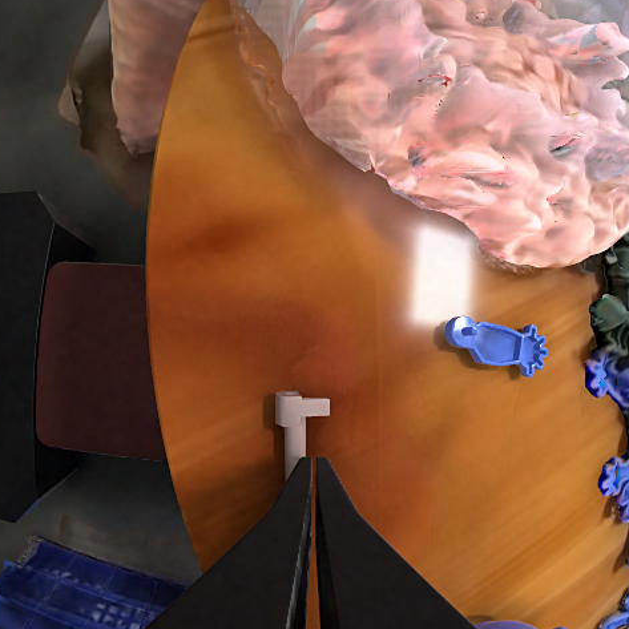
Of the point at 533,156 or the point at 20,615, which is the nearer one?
the point at 533,156

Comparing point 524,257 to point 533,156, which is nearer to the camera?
point 533,156

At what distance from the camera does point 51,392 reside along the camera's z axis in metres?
0.487

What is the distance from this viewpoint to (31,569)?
0.560 metres

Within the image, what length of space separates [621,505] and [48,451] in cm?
79.8

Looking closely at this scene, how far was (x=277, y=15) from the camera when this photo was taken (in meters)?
0.112

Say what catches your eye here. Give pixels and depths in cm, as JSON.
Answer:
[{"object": "pale peg", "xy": [294, 410], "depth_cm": 10.7}]

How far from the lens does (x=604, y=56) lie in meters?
0.079

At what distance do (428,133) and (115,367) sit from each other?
0.532 m

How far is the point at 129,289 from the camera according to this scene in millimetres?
525

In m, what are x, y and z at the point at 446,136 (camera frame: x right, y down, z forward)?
(0.038, -0.055, 0.105)

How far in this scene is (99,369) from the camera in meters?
0.506

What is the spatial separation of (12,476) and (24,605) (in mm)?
274

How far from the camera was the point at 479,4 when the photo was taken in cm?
9.1

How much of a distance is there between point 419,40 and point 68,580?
0.996 meters

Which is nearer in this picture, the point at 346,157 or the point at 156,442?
the point at 346,157

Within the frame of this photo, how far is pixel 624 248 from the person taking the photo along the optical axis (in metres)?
0.136

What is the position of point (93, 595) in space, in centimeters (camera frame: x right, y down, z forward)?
(-48.9, 57.5, 58.1)
